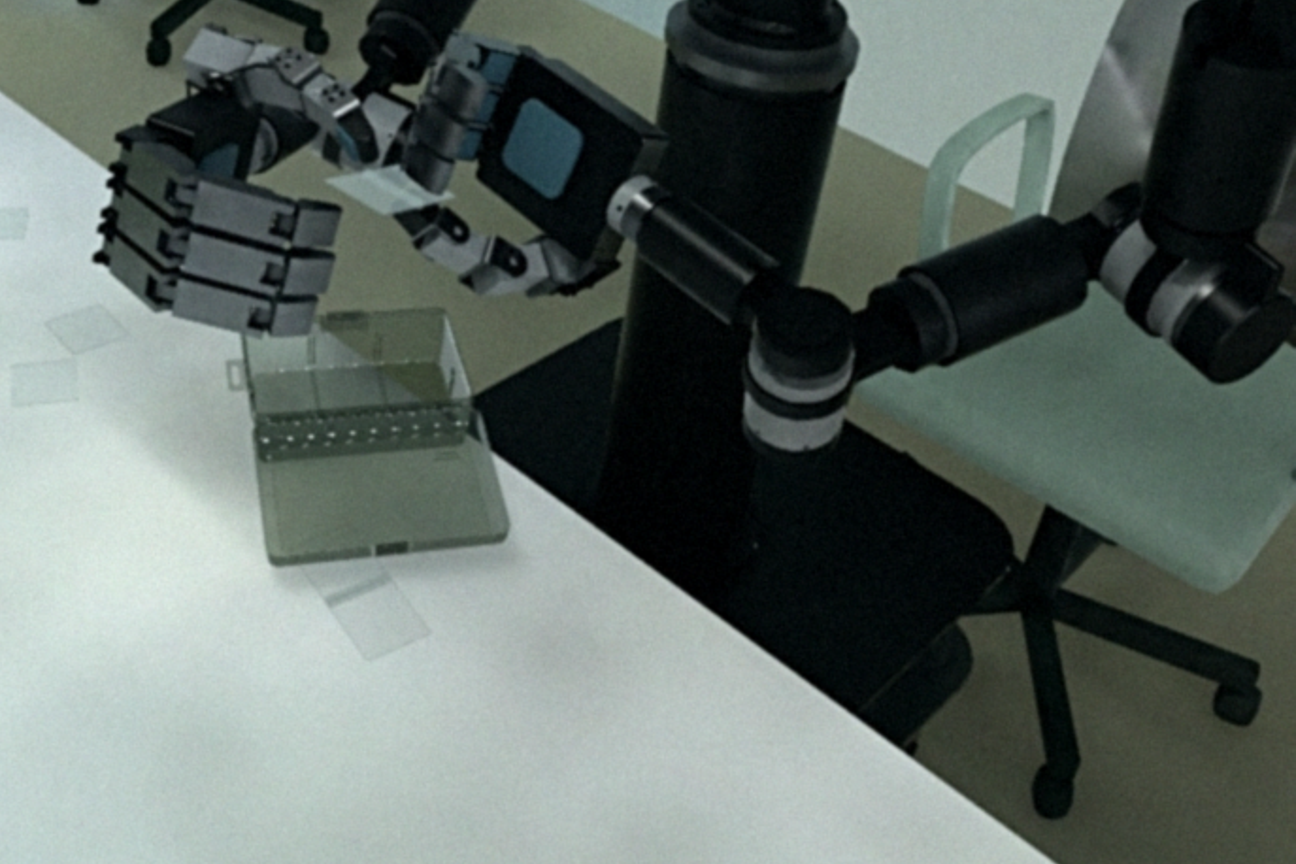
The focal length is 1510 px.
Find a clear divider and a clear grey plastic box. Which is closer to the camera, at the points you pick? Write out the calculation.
Clear divider: at (398, 195), depth ≈ 98.4 cm
Clear grey plastic box: at (376, 431), depth ≈ 109.4 cm
Compare the depths: 98.4 < 109.4
Closer: clear divider
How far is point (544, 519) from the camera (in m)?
1.08
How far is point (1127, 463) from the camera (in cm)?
163.5
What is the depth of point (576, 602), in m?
1.02
